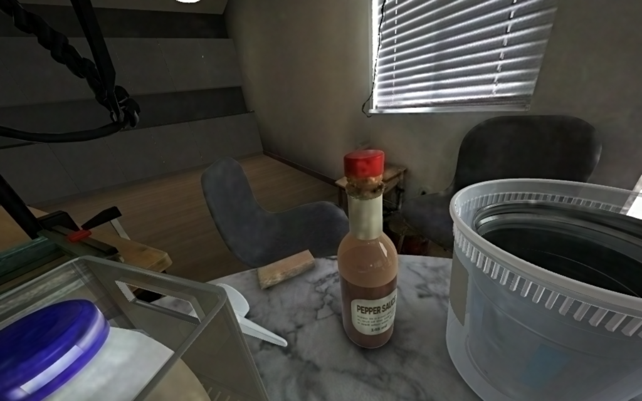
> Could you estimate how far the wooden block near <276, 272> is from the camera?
approx. 272mm
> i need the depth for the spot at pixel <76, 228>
approx. 551mm
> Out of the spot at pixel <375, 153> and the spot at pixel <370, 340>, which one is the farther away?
the spot at pixel <370, 340>
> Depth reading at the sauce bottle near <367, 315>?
approx. 168mm
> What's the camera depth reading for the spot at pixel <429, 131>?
approx. 1292mm
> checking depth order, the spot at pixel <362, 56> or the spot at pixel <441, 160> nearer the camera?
the spot at pixel <441, 160>
